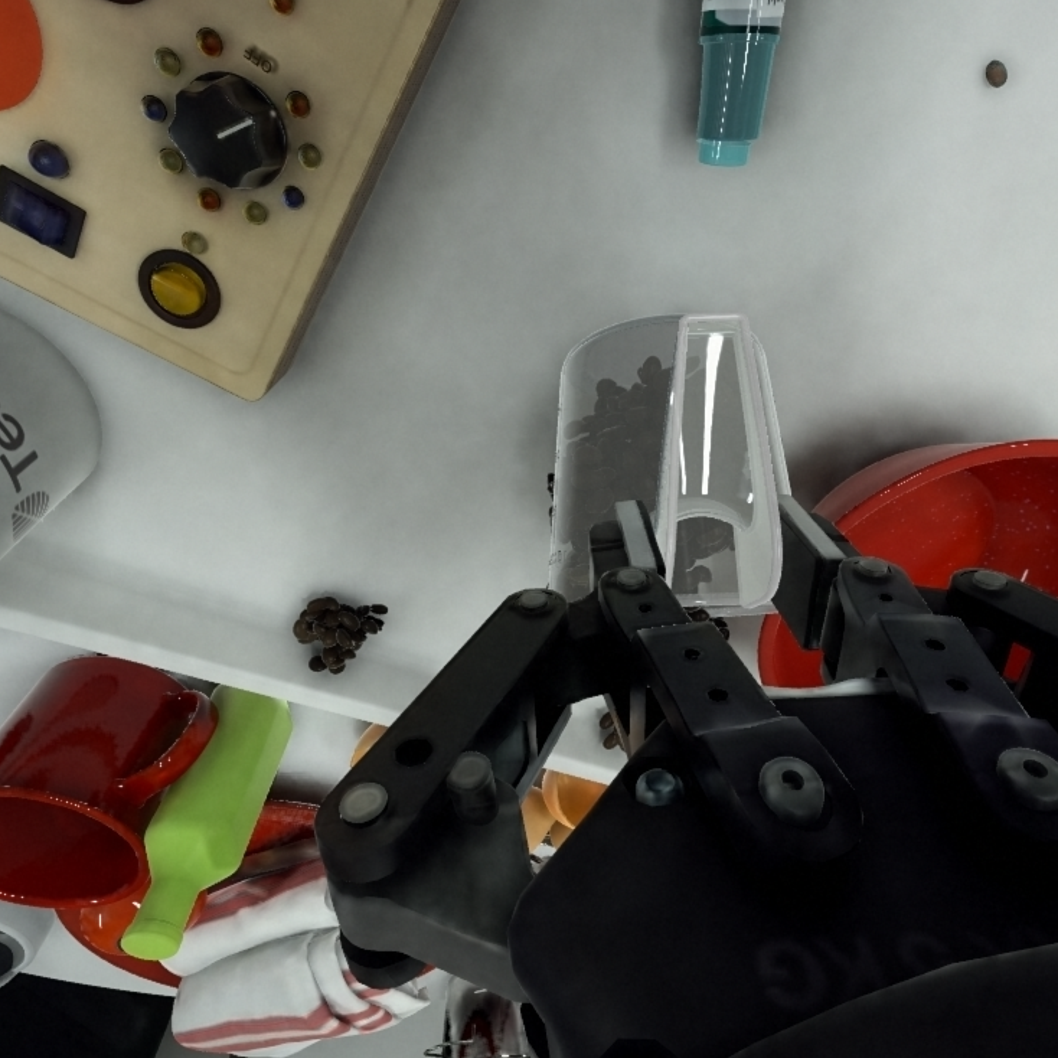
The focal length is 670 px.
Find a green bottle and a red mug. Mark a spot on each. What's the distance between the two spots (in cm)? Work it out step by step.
Green bottle: pixel (179, 859), depth ~ 27.9 cm
Red mug: pixel (92, 810), depth ~ 27.3 cm
Offset across the image ~ 3.9 cm
Depth offset = 27.9 - 27.3 = 0.6 cm
Total distance = sqrt(offset across the image**2 + depth offset**2) = sqrt(3.9**2 + 0.6**2) = 3.9 cm
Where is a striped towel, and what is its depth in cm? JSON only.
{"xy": [252, 986], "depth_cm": 40.2}
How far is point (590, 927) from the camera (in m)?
0.07
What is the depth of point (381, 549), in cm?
30.1
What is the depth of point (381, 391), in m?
0.26
